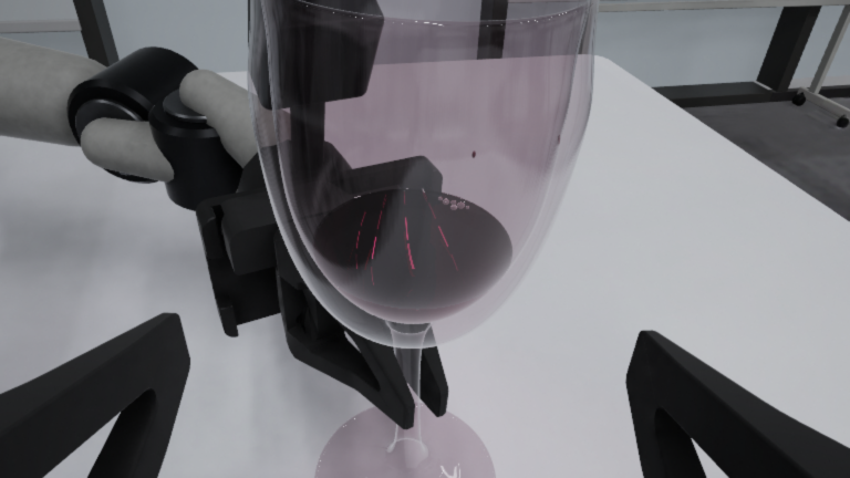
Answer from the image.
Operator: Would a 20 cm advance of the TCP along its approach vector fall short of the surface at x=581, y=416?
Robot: no
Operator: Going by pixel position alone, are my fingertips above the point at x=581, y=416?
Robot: Yes.
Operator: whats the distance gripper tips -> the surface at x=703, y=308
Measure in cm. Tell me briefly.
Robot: Something like 38.5 cm.
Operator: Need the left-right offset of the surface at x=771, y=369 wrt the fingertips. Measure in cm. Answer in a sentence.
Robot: It comes to 23.1 cm to the right.
